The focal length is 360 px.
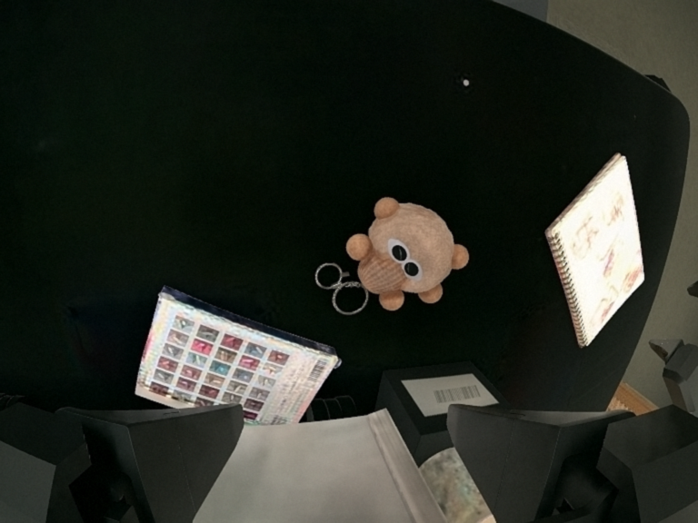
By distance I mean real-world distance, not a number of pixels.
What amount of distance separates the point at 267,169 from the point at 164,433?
19.0 cm

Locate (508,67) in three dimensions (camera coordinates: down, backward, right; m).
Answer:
(-0.164, -0.253, 0.135)

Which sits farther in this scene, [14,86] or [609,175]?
[609,175]

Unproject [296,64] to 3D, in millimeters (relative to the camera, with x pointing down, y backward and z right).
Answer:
(-133, -215, -35)

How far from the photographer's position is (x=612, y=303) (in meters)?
0.395

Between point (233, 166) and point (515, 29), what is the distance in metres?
0.261

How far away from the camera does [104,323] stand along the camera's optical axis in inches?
9.41

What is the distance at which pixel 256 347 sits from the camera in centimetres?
26.2

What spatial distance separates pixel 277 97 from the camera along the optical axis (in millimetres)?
221

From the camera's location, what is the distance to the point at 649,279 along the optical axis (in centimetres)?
42.7

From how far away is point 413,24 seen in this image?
0.223 meters

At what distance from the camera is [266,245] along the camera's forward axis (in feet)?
0.837

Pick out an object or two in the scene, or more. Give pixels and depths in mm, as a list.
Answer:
- white spiral notebook (603, 227): 339 mm
- plush keychain (416, 245): 232 mm

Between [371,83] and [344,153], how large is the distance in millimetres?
55

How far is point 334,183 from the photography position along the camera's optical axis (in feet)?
0.829

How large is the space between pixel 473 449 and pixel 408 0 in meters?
0.280

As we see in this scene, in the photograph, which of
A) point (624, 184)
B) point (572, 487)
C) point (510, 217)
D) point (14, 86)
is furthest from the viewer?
point (624, 184)

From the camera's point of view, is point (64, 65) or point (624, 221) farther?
point (624, 221)
